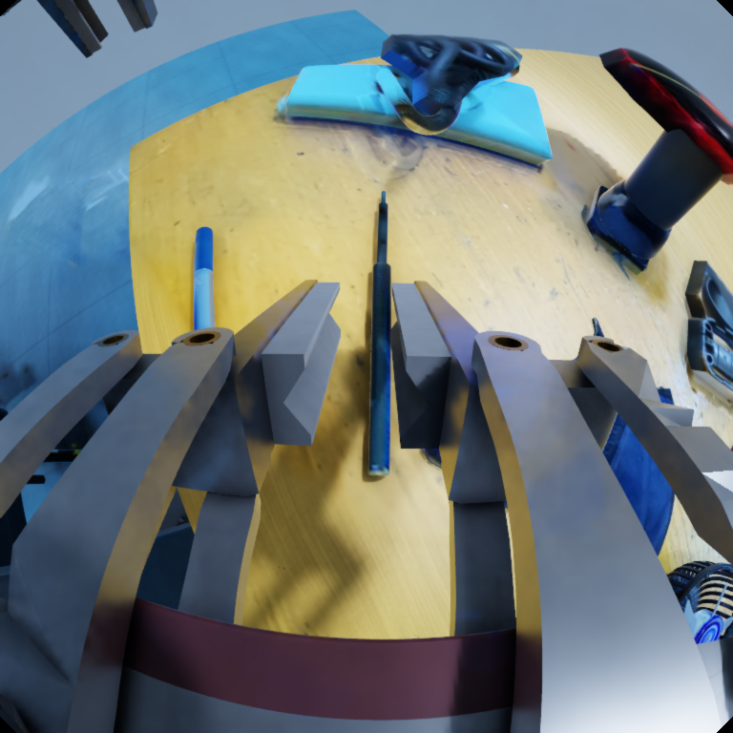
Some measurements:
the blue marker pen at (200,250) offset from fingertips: left by 8.2 cm, up by 1.9 cm, forward by 4.7 cm
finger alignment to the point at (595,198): right by 13.8 cm, up by 5.5 cm
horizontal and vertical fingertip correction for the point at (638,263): right by 15.2 cm, up by 2.1 cm
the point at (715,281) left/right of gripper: right
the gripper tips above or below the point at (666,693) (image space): above
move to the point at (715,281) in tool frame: right by 22.0 cm, up by 2.3 cm, forward by 4.1 cm
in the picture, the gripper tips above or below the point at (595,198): below
